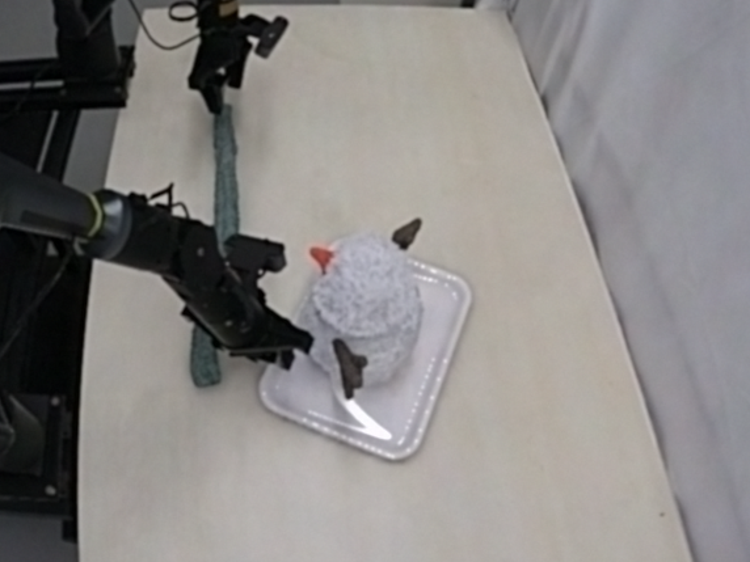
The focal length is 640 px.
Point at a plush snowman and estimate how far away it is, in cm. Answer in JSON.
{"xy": [376, 295], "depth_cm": 61.7}
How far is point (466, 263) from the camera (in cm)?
87.7
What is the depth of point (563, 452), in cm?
73.7
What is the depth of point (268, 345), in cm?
62.7
